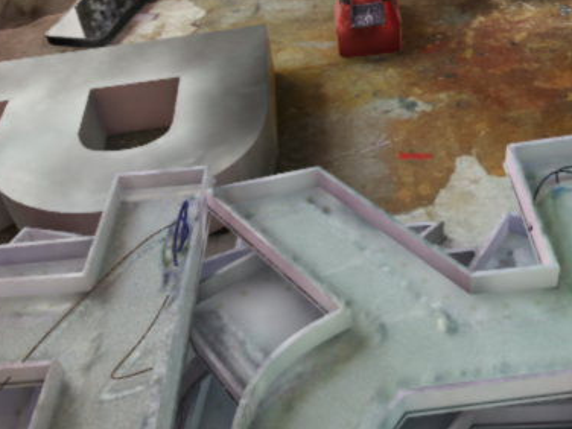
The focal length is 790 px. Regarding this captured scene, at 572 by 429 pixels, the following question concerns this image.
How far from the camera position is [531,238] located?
44.2 cm

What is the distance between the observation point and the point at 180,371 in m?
0.407

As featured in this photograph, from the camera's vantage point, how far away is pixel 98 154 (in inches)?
24.66

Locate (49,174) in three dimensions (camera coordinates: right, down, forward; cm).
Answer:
(-18.5, -3.1, 61.6)

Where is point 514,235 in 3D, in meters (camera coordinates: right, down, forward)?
(0.137, 0.012, 0.471)

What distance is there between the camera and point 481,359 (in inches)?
15.27

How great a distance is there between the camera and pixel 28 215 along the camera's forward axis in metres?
0.601

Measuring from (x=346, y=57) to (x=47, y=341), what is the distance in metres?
0.447

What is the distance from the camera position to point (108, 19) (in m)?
0.879

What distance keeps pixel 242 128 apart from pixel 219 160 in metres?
0.041

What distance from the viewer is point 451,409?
37.1 centimetres

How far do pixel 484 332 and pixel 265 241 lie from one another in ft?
0.429

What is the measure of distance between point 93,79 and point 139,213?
24.8cm

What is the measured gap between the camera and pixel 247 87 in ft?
2.188

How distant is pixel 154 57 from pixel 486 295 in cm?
42.7

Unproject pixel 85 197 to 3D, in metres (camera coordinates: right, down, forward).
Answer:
(-0.149, -0.013, 0.588)

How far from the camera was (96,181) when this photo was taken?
600 mm

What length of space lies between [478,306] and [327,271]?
8.5 centimetres

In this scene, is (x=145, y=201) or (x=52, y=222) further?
(x=52, y=222)
